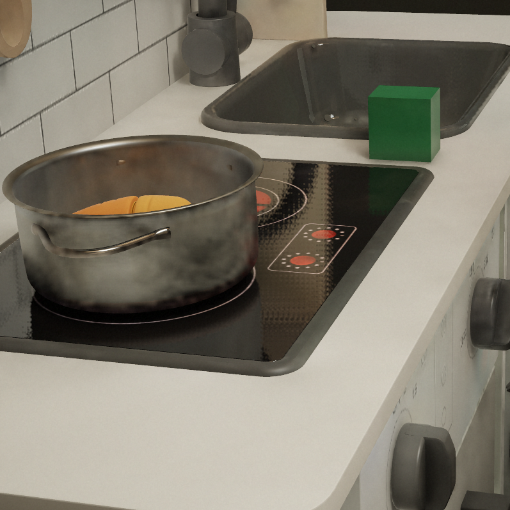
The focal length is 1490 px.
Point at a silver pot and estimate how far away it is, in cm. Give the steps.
Pixel: (181, 237)
Edge pixels: (19, 235), (257, 213)
Size in the image = sqrt((257 - 19)**2 + (235 - 213)**2) = 239 px
Real size ~ 10.9 cm
Depth = focal length * real size / size in the image = 1490 * 10.9 / 239 = 68.0 cm
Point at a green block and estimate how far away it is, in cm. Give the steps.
Pixel: (396, 125)
Edge pixels: (404, 86), (404, 161)
Size in the image = 161 - 86 = 75 px
Real size ~ 4.5 cm
Depth = focal length * real size / size in the image = 1490 * 4.5 / 75 = 89.4 cm
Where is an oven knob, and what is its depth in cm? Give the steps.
Pixel: (486, 326)
Edge pixels: (492, 349), (499, 278)
Size in the image = sqrt((499 - 492)**2 + (349 - 278)**2) = 71 px
Real size ~ 4.0 cm
Depth = focal length * real size / size in the image = 1490 * 4.0 / 71 = 83.9 cm
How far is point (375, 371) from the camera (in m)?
0.626
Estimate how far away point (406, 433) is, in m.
0.672
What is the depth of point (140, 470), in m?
0.557
